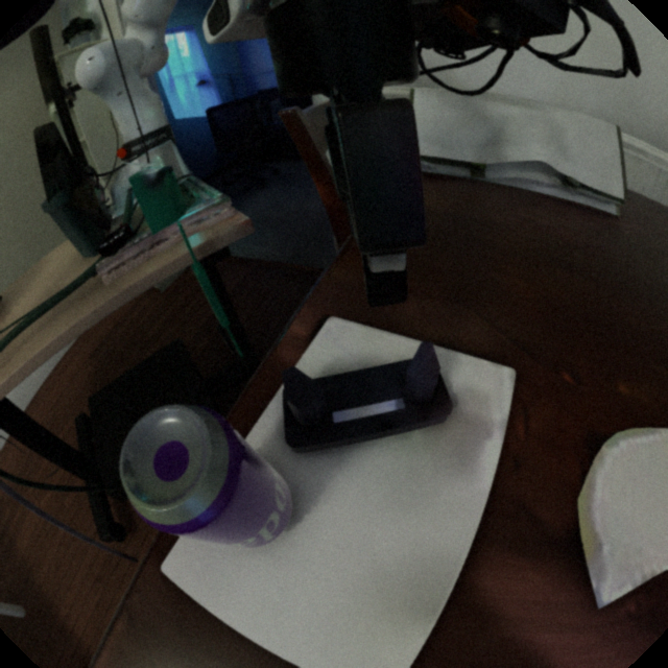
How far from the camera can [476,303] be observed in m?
0.326

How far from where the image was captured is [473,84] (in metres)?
0.629

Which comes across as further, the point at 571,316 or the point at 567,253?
the point at 567,253

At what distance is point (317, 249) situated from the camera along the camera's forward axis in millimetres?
1777

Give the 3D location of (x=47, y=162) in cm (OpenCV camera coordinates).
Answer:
(-52.2, -31.3, 31.9)

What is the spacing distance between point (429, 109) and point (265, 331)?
112.2cm

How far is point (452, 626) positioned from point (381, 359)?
0.779ft

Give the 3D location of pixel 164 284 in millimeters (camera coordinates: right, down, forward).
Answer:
(-1081, -316, 1734)

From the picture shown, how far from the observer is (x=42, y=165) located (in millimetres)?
314

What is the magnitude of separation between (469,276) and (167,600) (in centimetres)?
46.7

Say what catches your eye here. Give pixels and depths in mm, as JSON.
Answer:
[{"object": "purple can", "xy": [166, 453], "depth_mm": 120}]

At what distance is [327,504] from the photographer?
0.202 m

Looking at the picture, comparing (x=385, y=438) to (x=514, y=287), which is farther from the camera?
(x=514, y=287)

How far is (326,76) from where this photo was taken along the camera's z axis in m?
0.099

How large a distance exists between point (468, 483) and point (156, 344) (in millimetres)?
1618

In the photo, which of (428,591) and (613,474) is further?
(613,474)

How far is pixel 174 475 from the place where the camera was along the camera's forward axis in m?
0.112

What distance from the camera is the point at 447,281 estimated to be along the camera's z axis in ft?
1.165
